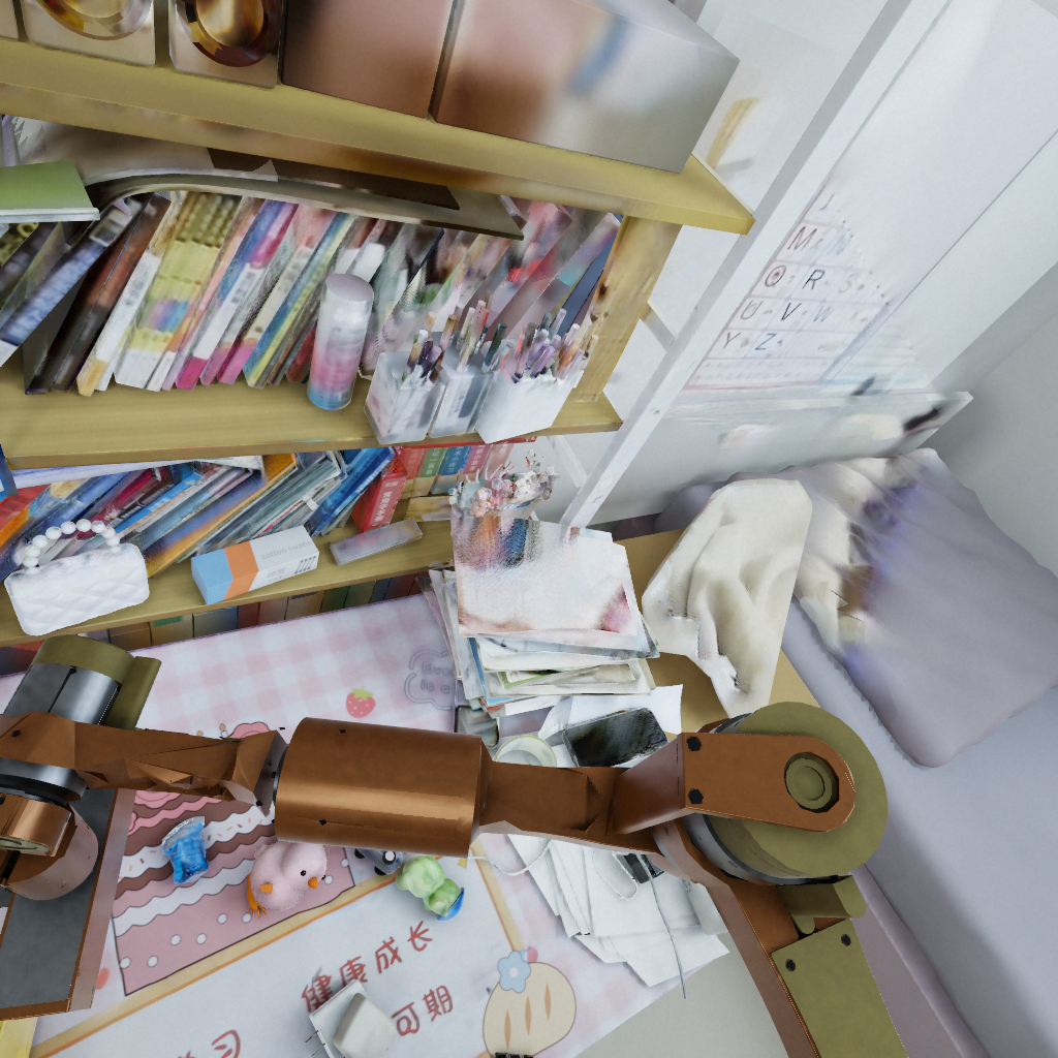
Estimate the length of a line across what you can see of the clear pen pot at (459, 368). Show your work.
Actual size ≈ 15.7 cm
Edge pixels: (458, 433), (492, 291)
Apparent size = √((492 - 458)² + (433 - 291)²) = 146 px
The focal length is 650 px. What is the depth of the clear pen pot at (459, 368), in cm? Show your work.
Depth = focal length · actual size / apparent size = 650 · 15.7 / 146 = 69.9 cm
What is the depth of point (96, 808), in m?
0.427
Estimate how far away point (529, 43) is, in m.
0.480
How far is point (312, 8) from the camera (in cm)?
41.5
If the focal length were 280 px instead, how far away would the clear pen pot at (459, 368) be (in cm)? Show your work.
Depth = focal length · actual size / apparent size = 280 · 15.7 / 146 = 30.1 cm
